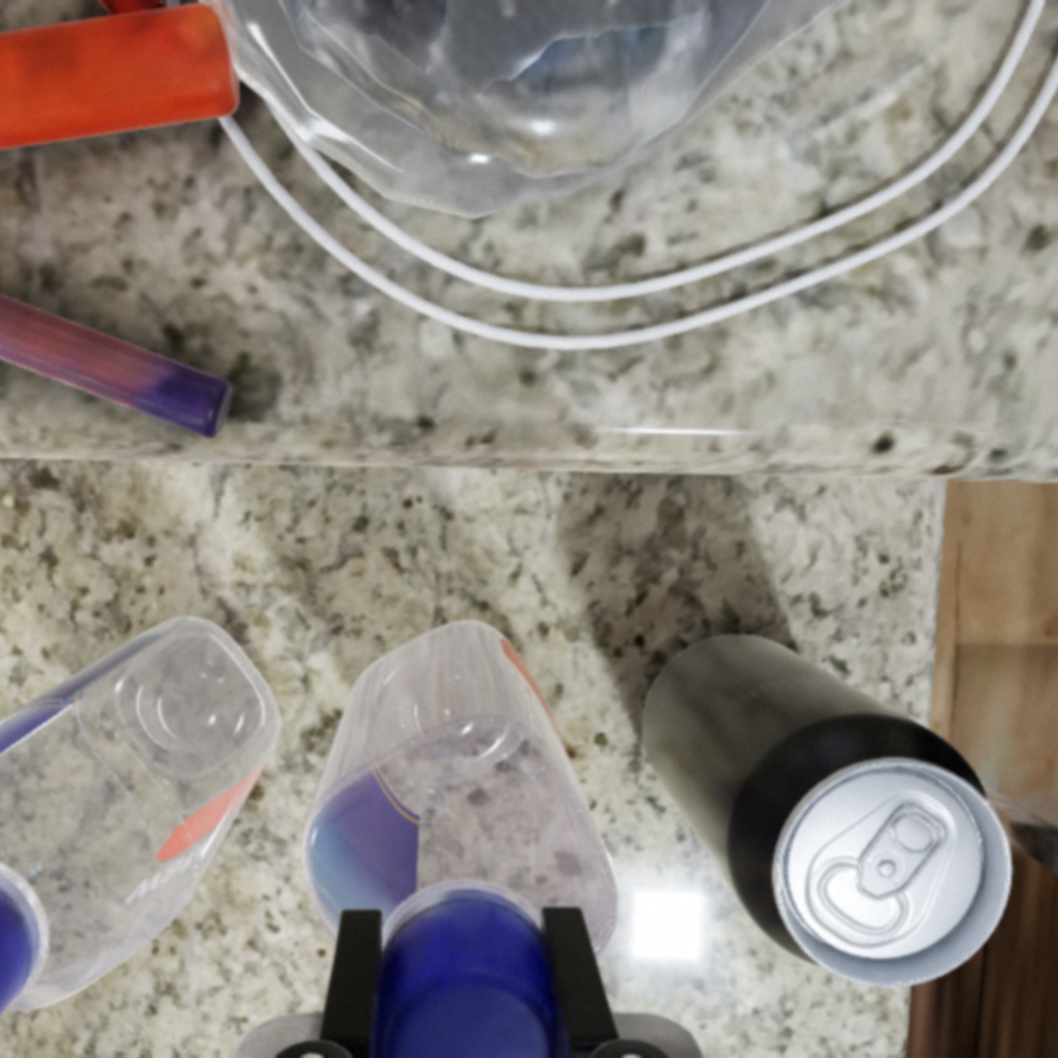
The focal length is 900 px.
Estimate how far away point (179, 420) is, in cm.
19.4
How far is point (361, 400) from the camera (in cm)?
20.4
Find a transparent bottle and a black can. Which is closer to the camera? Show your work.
Transparent bottle: at (460, 741), depth ≈ 18.7 cm
Black can: at (850, 797), depth ≈ 20.9 cm
Depths: 18.7 < 20.9
Answer: transparent bottle
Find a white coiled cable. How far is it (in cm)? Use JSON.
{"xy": [981, 185], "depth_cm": 19.6}
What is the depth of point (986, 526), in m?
1.244
